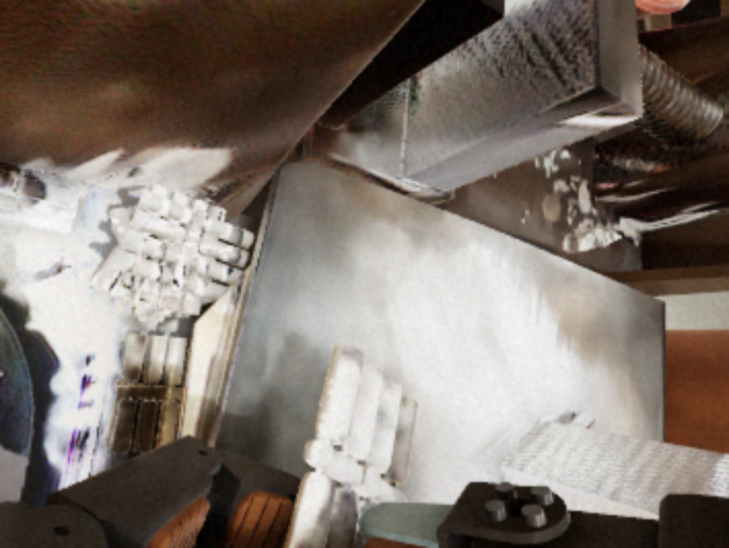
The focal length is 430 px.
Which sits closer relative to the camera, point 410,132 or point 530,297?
point 410,132

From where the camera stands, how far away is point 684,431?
431mm

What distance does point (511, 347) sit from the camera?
261mm

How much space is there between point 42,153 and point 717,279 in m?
0.406

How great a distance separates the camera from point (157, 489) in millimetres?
78

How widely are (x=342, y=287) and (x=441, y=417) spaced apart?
85 mm

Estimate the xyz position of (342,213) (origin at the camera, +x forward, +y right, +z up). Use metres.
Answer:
(0.209, -0.012, 0.029)

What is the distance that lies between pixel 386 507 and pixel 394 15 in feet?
0.405

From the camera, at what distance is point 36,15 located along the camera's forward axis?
4.44 inches

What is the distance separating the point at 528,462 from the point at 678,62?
31.1cm

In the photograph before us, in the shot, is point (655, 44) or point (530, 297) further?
point (655, 44)

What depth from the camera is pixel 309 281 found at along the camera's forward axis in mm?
194

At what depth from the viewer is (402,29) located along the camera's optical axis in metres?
0.151

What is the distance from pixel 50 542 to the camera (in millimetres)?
54

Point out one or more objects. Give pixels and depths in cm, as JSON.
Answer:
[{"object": "flat rectangular board", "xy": [206, 359], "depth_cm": 17.3}]

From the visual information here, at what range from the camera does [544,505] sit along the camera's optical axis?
0.090m

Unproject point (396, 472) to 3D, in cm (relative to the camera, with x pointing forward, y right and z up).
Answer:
(13.1, 0.8, -5.9)

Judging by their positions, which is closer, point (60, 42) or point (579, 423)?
point (60, 42)
